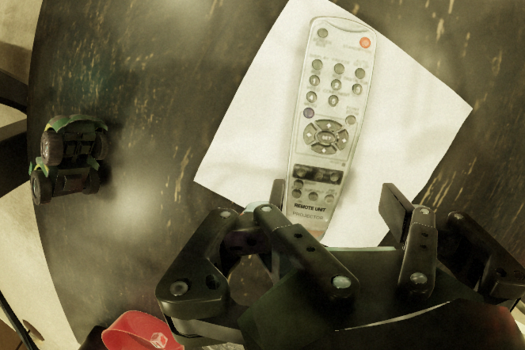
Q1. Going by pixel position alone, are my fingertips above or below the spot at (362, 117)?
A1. Below.

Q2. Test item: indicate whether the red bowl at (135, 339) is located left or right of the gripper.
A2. left

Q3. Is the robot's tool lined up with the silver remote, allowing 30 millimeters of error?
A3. No.

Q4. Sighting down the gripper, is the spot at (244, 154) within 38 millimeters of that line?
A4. No.

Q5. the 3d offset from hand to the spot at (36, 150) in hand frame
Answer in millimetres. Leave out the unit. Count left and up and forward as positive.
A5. [301, 27, 28]

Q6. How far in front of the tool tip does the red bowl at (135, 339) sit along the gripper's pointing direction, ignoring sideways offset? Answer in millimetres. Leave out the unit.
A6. 20

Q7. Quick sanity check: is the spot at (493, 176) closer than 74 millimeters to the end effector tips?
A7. No.

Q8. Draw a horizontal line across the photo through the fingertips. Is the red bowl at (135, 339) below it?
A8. Yes.

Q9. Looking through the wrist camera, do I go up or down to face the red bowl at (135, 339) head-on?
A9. down

